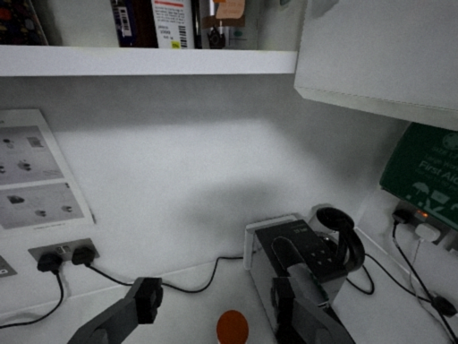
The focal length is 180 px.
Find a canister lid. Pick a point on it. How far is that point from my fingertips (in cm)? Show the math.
Where the fingertips would meet: pixel (217, 283), depth: about 12.0 cm
Canister lid: pixel (228, 331), depth: about 42.7 cm
Forward = object depth - fingertip depth = 42.7 - 12.0 = 30.7 cm
Right of the fingertips: about 0.7 cm
Down from the fingertips: about 29.9 cm
Total distance = sqrt(forward^2 + right^2 + down^2) = sqrt(30.7^2 + 0.7^2 + 29.9^2) = 42.9 cm
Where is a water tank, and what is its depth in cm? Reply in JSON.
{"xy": [248, 240], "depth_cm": 59.1}
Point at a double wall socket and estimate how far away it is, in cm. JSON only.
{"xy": [67, 255], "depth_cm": 52.4}
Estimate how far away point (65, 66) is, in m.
0.13
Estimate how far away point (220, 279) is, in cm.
66.3
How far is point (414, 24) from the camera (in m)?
0.09
